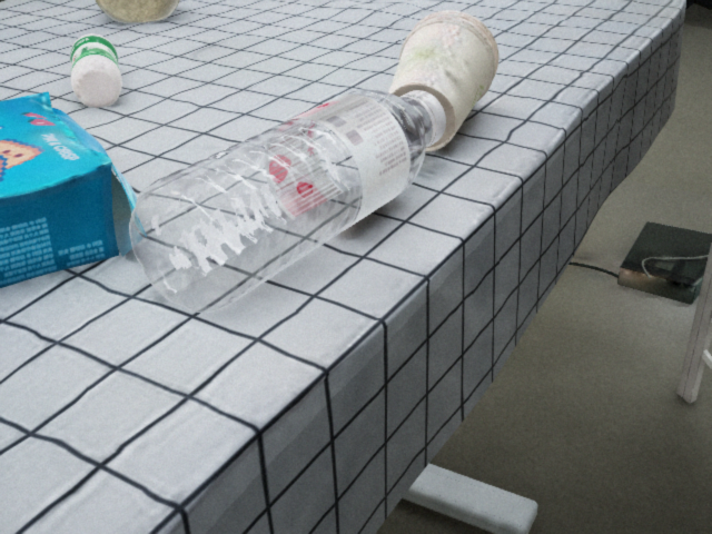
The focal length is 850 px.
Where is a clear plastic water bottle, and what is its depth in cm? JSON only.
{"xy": [205, 248], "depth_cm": 37.1}
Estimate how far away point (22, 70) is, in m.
0.746
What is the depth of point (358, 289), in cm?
42.3
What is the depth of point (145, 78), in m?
0.723
